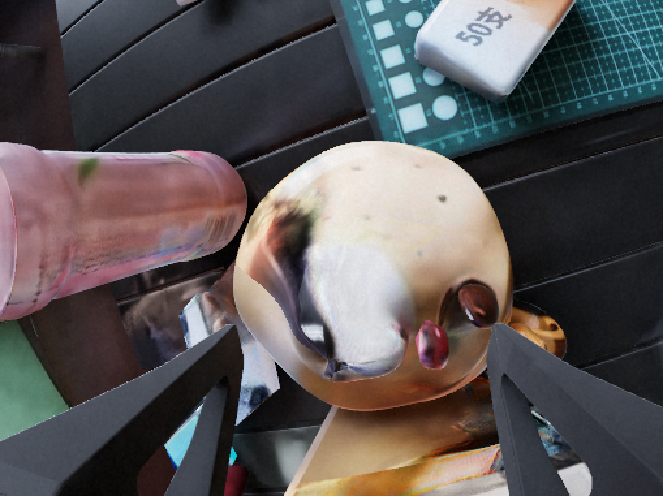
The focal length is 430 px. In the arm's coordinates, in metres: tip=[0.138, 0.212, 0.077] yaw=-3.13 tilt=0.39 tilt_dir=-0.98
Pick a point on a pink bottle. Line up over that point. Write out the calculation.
Pink bottle: at (80, 240)
Where the gripper would land: (394, 292)
Error right in the picture ≈ -0.099 m
Error up in the picture ≈ 0.028 m
Picture right, in the arm's axes = (cos(yaw), sin(yaw)) = (cos(-3.13), sin(-3.13)) = (-1.000, -0.012)
Picture up, in the arm's axes = (-sin(yaw), cos(yaw)) = (0.012, -1.000)
Move = error right × picture right + error up × picture up = -0.099 × (-1.000, -0.012) + 0.028 × (0.012, -1.000) = (0.099, -0.027) m
New position = tip + move = (0.138, 0.212) + (0.099, -0.027) = (0.237, 0.185) m
Length of the move = √(0.099² + (-0.027)²) = 0.103 m
Lined up before moving (within 0.02 m)? 0.103 ≥ 0.02, so no
